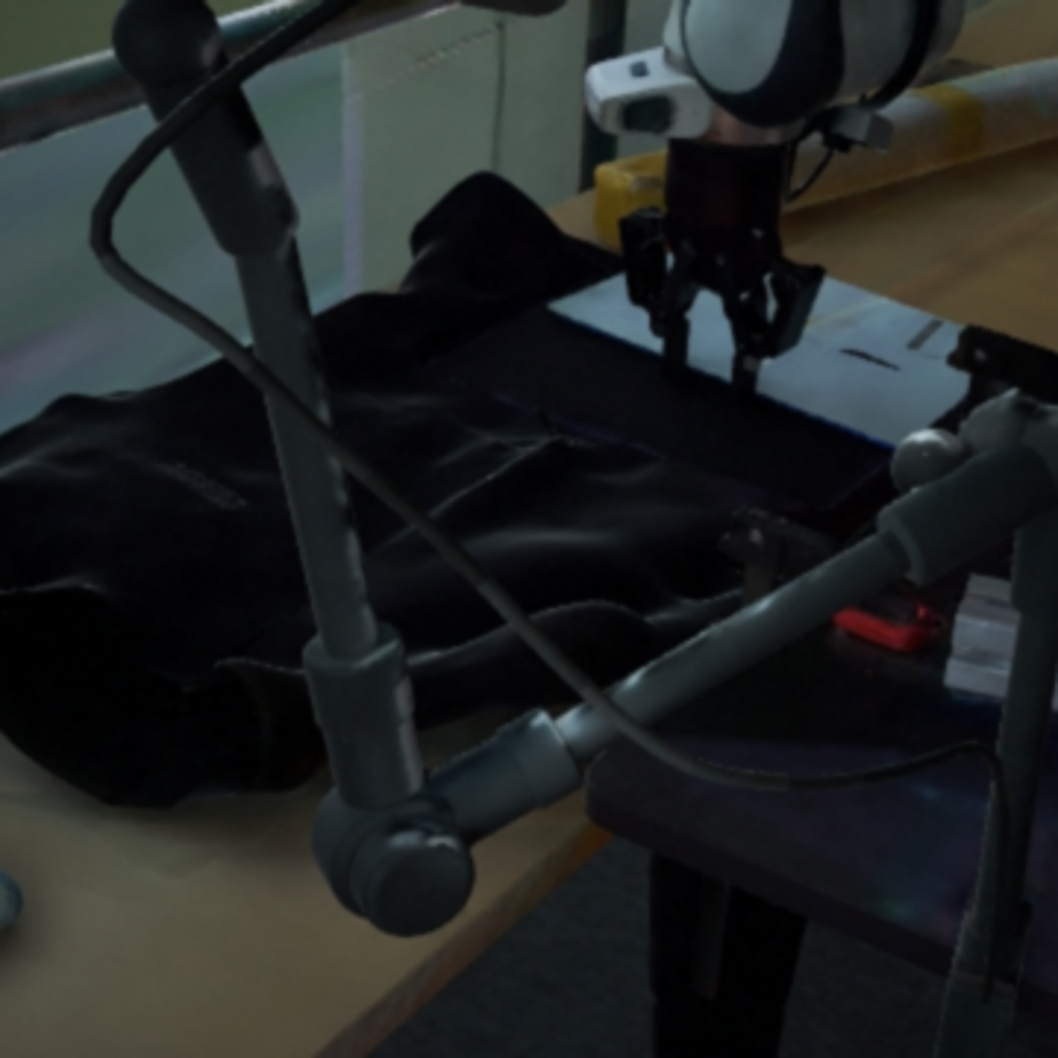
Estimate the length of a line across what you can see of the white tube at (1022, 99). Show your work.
True size: about 7.2 cm
Opposite edges: (1013, 65), (1034, 141)
Size in pixels = sqrt((1034 - 1013)^2 + (141 - 65)^2) = 79 px
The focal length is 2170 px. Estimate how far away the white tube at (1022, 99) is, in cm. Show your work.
Depth = focal length * true size / size in pixels = 2170 * 7.2 / 79 = 197.8 cm
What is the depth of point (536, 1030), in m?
1.892
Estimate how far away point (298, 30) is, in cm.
42.9
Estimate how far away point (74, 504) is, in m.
1.129
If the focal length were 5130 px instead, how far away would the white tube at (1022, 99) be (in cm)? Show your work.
Depth = focal length * true size / size in pixels = 5130 * 7.2 / 79 = 467.5 cm
